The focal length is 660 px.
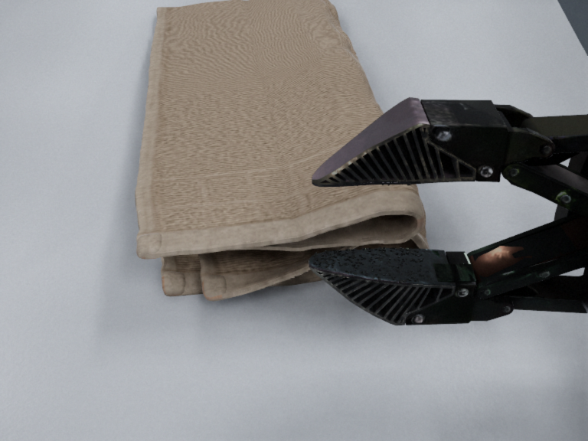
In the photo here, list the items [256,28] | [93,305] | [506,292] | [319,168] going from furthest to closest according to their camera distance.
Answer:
1. [256,28]
2. [93,305]
3. [506,292]
4. [319,168]

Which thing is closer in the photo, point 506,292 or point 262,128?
point 506,292

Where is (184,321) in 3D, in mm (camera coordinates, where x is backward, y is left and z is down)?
(-379, 63, 59)

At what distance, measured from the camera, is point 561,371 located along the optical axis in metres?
0.355

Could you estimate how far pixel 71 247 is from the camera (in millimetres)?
424

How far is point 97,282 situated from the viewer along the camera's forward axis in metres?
0.402

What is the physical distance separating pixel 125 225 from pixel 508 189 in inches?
10.60

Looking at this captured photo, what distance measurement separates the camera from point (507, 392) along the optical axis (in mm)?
345

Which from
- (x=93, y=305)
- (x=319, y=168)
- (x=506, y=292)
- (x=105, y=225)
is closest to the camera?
(x=319, y=168)

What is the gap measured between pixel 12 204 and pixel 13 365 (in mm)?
140

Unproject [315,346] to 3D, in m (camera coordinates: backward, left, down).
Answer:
(-0.367, -0.012, 0.070)

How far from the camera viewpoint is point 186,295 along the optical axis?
0.394m

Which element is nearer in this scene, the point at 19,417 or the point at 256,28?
the point at 19,417

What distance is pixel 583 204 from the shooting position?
0.276 metres

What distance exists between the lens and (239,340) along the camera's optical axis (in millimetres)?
370

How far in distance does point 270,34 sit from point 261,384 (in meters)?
0.342

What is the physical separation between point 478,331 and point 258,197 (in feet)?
0.487

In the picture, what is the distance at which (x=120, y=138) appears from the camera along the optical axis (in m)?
0.514

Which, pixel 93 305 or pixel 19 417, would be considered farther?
pixel 93 305

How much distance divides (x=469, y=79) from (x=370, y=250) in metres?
0.323

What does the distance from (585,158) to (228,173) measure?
8.14 inches

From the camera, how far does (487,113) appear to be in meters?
0.265

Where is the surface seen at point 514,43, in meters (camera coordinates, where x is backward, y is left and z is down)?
(-0.634, -0.213, -0.171)
